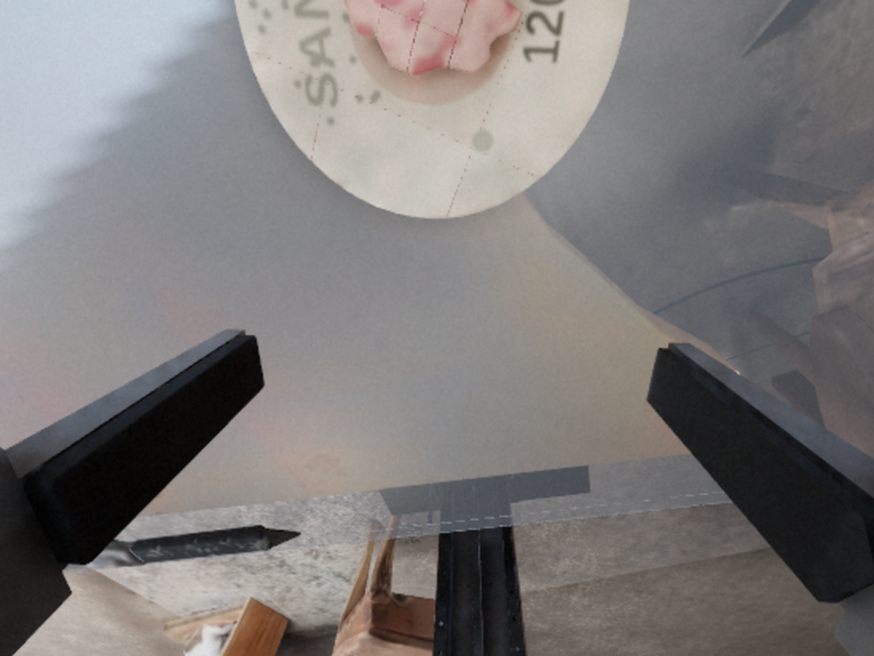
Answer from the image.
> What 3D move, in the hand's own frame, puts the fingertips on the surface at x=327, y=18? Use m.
Left: 0.032 metres; up: 0.074 metres; forward: 0.041 metres.
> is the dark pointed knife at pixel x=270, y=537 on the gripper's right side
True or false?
False.
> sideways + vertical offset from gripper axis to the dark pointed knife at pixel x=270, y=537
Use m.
Left: 0.103 metres; down: 0.148 metres.
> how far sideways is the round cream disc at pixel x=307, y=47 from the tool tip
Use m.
Left: 0.038 metres.
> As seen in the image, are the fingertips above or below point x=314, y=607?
Above.
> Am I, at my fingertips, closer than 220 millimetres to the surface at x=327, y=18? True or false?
True.
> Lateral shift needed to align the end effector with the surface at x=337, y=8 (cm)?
Left: 2.9 centimetres.
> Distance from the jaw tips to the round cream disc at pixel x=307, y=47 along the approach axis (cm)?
About 4.2 centimetres.
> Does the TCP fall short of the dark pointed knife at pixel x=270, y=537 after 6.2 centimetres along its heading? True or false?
True.
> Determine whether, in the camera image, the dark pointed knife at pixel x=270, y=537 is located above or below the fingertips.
Below.
